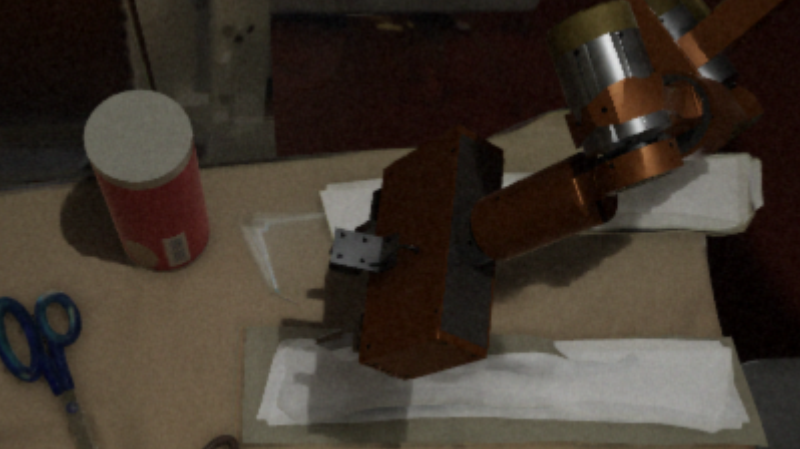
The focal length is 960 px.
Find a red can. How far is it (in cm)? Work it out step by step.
Position in the image: (149, 217)
Opposite edges: (104, 198), (198, 163)
Size in the image = √((198 - 104)² + (198 - 163)²) = 100 px
Real size ≈ 8.0 cm
Depth = focal length · real size / size in the image = 960 · 8.0 / 100 = 76.8 cm
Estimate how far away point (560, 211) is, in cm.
54.8
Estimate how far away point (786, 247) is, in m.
1.81
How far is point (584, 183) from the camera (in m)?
0.54
